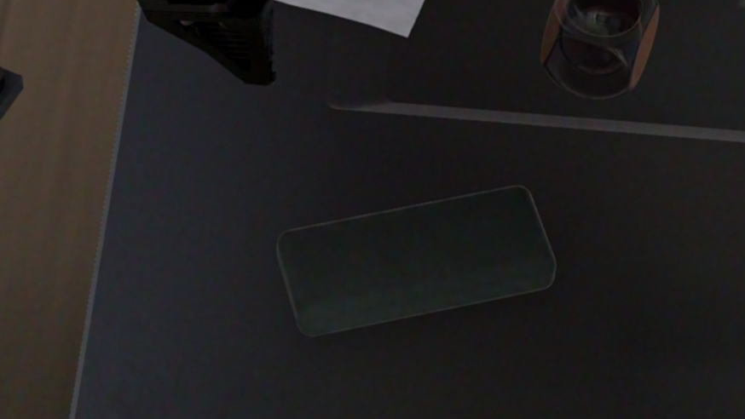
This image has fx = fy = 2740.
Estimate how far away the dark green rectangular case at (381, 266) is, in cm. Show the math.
True size ≈ 15.6 cm
Edge pixels: (285, 286), (545, 234)
Size in the image = √((545 − 285)² + (286 − 234)²) = 265 px
Depth = focal length × true size ÷ size in the image = 2740 × 15.6 ÷ 265 = 161.3 cm
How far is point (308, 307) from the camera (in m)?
1.574
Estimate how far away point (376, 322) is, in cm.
159.3
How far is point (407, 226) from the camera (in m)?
1.609
